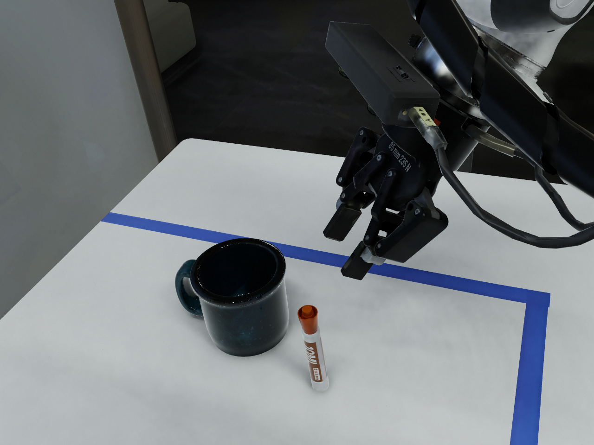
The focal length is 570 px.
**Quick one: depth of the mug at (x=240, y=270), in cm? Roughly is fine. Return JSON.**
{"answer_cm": 67}

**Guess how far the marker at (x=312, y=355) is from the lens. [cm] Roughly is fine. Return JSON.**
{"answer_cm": 55}

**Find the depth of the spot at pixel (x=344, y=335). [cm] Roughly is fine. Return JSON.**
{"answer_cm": 65}

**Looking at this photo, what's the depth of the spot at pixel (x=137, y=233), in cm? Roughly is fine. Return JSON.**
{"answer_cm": 83}

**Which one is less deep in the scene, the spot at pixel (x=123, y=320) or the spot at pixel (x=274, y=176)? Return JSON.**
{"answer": "spot at pixel (x=123, y=320)"}

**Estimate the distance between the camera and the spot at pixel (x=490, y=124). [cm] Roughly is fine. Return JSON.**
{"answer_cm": 45}

